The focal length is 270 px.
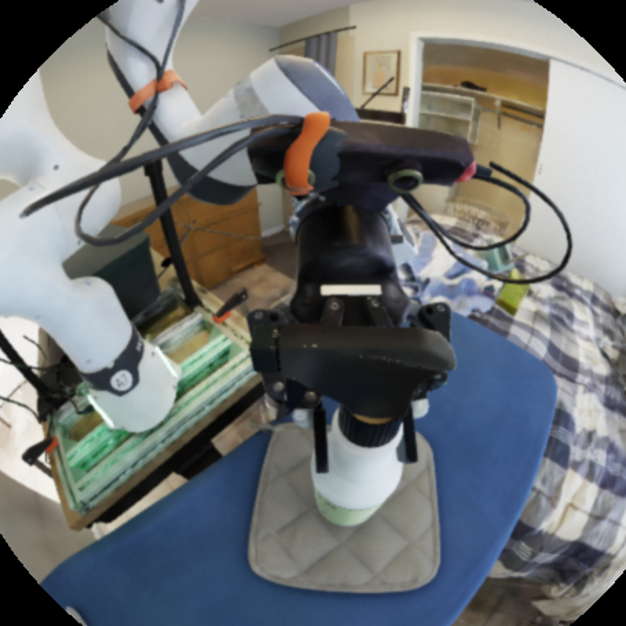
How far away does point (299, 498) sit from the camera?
0.245 metres

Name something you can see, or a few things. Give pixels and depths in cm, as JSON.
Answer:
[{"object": "plaid pillow", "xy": [623, 366], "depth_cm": 46.1}, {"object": "yellow-green box", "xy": [508, 293], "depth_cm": 76.0}]

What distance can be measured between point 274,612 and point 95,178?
1.178ft

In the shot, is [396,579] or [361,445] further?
[396,579]

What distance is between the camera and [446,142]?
0.120 metres

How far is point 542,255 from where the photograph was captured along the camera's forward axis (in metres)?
1.293

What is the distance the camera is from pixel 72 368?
17.64 inches

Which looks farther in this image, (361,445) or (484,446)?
(484,446)

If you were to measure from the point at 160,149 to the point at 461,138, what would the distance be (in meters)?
0.162

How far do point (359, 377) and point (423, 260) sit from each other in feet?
2.732

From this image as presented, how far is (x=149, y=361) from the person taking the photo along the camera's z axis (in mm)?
355

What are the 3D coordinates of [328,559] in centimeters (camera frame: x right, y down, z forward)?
(1.2, 24.8, 18.6)

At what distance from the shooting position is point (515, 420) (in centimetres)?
30.0

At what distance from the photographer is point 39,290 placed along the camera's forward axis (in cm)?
16.6

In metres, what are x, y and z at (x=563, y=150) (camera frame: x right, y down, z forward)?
(1.471, -1.012, 0.864)

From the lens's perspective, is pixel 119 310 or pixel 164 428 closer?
pixel 119 310

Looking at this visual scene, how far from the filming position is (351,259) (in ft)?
0.540

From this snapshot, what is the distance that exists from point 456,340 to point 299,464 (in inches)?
14.11
